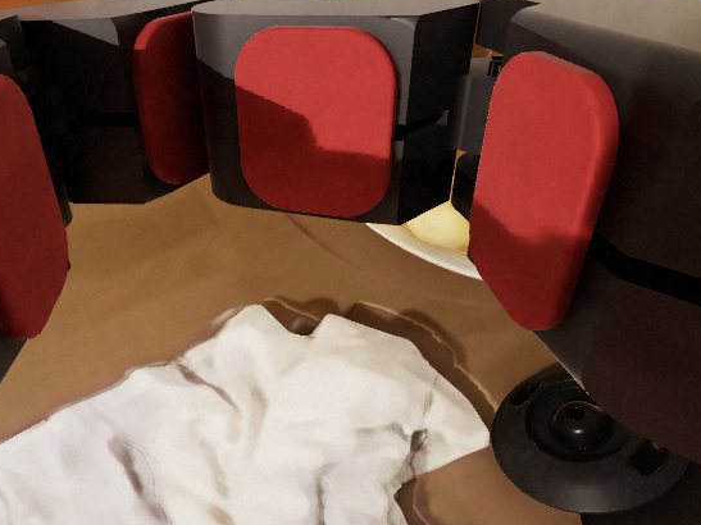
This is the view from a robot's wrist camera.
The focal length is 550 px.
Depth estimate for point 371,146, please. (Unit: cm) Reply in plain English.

Close to 10.2 centimeters.

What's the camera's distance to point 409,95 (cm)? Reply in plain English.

The camera is 9.9 centimeters from point 409,95.

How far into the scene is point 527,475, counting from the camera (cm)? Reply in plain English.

27.7 centimeters.

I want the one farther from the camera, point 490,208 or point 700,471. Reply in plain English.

Probably point 700,471.

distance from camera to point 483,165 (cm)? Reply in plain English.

I'd estimate 8.9 centimeters.

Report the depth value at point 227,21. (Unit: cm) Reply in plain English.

Approximately 9.9 centimeters.

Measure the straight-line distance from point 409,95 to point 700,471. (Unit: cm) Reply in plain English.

24.1 centimeters or so.

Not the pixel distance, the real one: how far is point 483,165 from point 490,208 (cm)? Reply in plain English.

Estimated: 0.7 centimeters.

